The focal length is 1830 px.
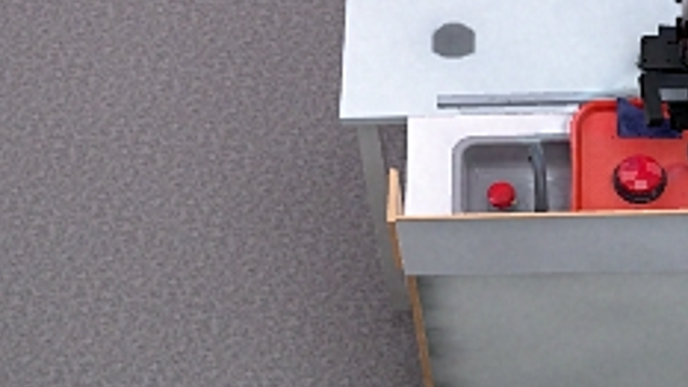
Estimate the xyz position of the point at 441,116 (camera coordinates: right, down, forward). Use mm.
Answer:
(168, -132, 3144)

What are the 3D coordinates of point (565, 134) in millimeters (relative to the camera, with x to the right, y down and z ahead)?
(376, -100, 3092)

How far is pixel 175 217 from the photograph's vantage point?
398.0 centimetres

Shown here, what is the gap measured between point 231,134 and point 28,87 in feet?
1.66

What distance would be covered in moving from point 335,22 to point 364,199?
492 millimetres

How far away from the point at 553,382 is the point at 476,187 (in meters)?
0.46

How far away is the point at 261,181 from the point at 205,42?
0.42 m

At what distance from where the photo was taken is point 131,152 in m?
4.08

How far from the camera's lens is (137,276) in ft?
12.83

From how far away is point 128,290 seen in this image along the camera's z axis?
12.778 feet

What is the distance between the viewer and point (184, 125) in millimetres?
4108

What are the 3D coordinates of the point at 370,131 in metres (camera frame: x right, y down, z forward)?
(0.047, -0.110, 3.233)

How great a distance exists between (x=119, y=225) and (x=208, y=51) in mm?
489

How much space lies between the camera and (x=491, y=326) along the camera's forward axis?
125.97 inches

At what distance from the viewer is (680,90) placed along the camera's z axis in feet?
9.45

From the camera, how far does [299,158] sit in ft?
13.21

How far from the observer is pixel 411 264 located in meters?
2.99

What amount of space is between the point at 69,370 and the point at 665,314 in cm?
131.7
